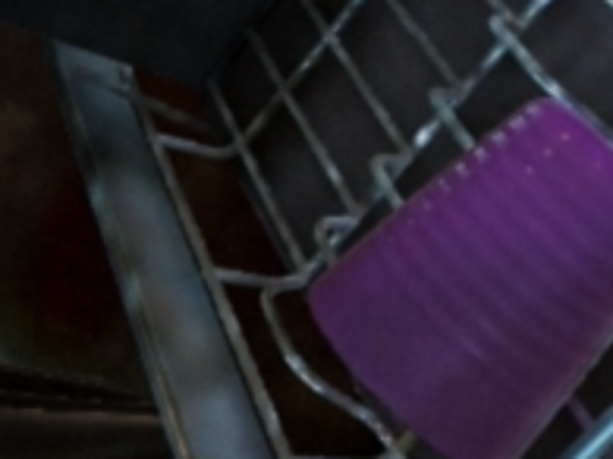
Along the camera's viewing axis, the point at 51,306 is 0.66 m out.
The camera is separated from the point at 341,20 by 0.45 m.
Comparing the point at 130,300 with the purple cup @ 579,237, the nearer to the camera is the purple cup @ 579,237.
From the lens, the point at 20,259 is about 0.71 m away.
The range from the camera to the point at 517,95 is 0.39 m.
The 3D distance between the point at 20,259 and the purple cup @ 579,237 comes to 0.51 m.
